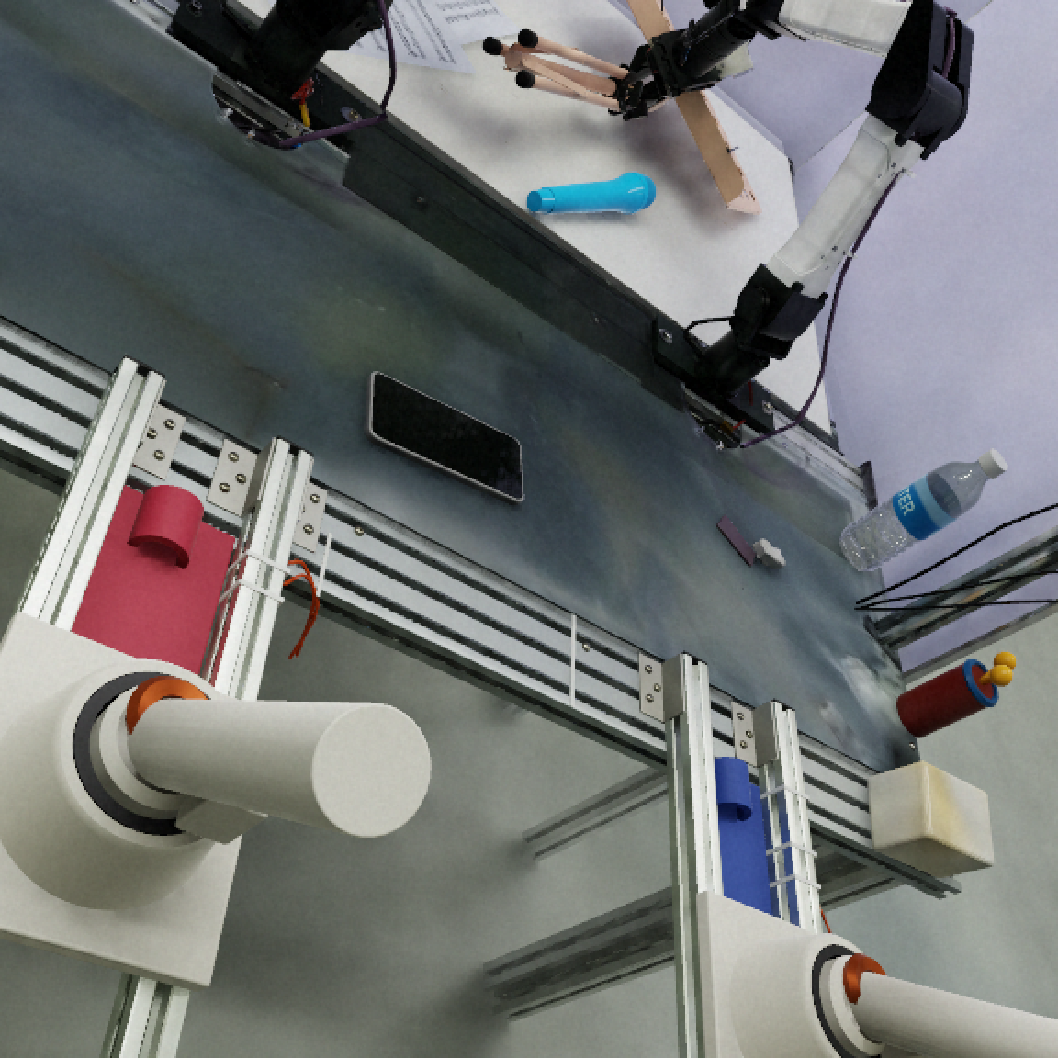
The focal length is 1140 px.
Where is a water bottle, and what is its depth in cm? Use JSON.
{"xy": [945, 487], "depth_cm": 129.9}
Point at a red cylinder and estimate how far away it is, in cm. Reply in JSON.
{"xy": [970, 695], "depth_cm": 122.5}
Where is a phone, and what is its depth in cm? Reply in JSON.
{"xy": [405, 432], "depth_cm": 97.0}
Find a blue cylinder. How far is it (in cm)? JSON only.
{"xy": [574, 199], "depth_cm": 134.3}
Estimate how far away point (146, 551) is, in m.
0.756
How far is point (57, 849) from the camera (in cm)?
55.5
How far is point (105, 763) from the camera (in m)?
0.550
